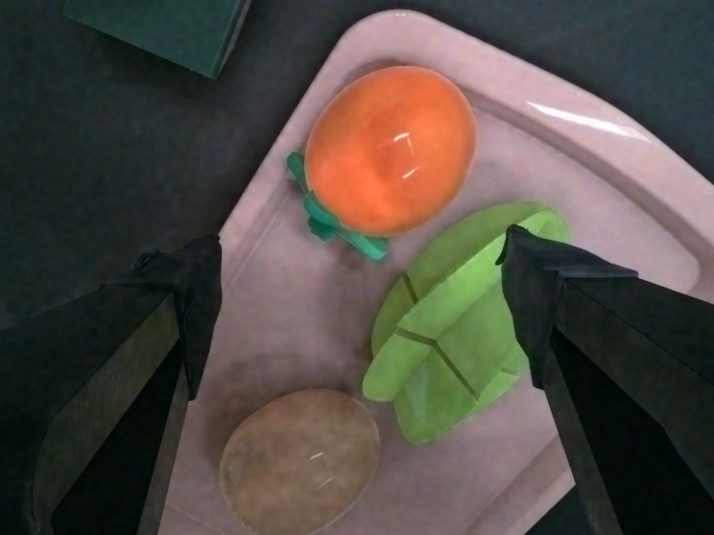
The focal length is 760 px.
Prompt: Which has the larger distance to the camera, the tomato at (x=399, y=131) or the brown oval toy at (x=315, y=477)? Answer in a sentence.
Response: Measured from the camera, the farther of the tomato at (x=399, y=131) and the brown oval toy at (x=315, y=477) is the brown oval toy.

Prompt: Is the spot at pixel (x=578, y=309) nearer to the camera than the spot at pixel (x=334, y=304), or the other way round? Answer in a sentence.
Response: Between the spot at pixel (x=334, y=304) and the spot at pixel (x=578, y=309), the one more in the foreground is the spot at pixel (x=578, y=309).

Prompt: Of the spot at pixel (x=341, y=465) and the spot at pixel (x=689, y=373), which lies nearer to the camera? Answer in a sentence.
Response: Depth-wise, of the spot at pixel (x=341, y=465) and the spot at pixel (x=689, y=373), the nearer is the spot at pixel (x=689, y=373).

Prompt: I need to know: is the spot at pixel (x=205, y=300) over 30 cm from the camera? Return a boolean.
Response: False

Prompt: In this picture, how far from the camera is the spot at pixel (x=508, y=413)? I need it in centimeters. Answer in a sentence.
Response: The distance between the lens and the spot at pixel (x=508, y=413) is 26.7 cm.

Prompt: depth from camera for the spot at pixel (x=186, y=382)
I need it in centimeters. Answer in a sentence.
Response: From where the picture was taken, the spot at pixel (x=186, y=382) is about 12.9 cm away.

